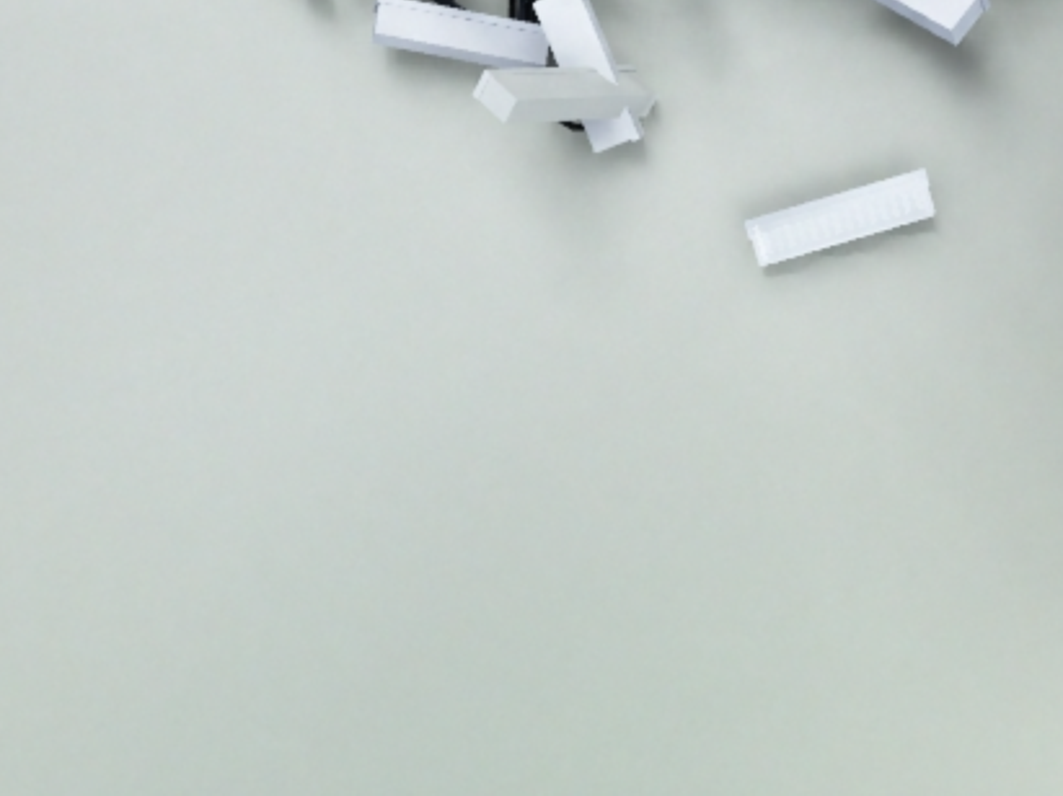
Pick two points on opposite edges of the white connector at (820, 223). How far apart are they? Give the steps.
True size ~ 3.0 cm
Endpoints: (752, 243), (928, 192)
Size in the image = sqrt((928 - 752)**2 + (243 - 192)**2) = 183 px
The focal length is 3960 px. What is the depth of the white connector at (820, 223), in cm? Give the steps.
Distance = focal length * true size / size in the image = 3960 * 3.0 / 183 = 64.9 cm
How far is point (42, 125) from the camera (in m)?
0.666
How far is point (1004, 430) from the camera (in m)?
0.655
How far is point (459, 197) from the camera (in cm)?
66.2
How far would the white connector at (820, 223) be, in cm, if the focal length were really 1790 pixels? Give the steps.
Distance = focal length * true size / size in the image = 1790 * 3.0 / 183 = 29.3 cm
